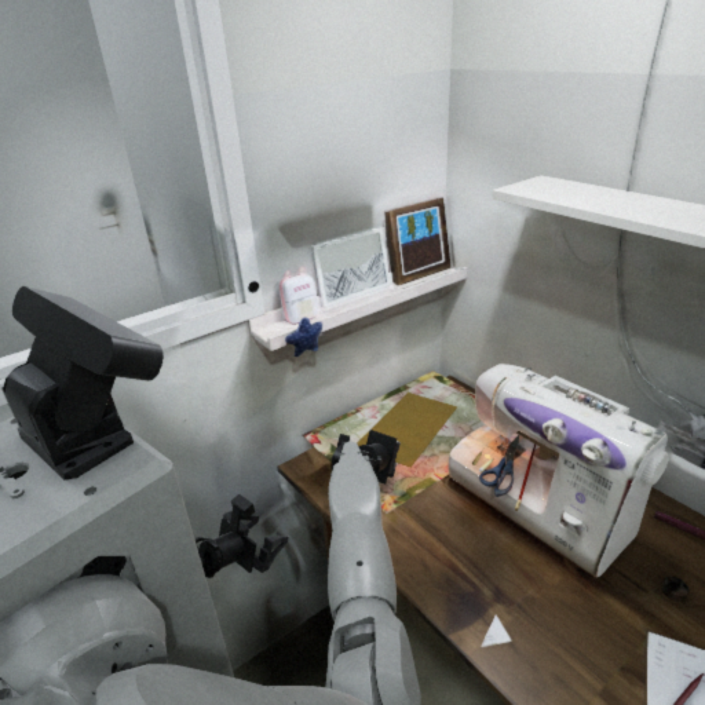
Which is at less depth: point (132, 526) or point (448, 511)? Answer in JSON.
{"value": "point (132, 526)"}
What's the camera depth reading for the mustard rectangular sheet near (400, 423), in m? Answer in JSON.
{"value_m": 1.391}
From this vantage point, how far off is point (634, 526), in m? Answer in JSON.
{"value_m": 1.023}
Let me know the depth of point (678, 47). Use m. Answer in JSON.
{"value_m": 0.887}
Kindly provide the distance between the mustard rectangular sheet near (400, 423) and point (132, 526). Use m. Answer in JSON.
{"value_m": 0.991}
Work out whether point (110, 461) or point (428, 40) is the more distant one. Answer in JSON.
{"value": "point (428, 40)"}
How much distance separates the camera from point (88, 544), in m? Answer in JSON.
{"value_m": 0.420}
